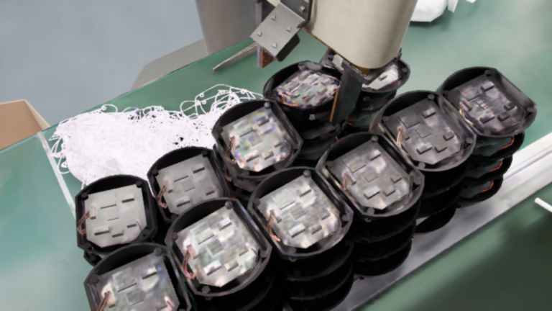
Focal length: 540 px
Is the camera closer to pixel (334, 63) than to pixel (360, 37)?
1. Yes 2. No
2.
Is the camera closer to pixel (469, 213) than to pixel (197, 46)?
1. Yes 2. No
1.
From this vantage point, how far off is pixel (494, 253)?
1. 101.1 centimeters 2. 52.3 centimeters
2.
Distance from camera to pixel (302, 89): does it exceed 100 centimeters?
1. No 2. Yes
1.
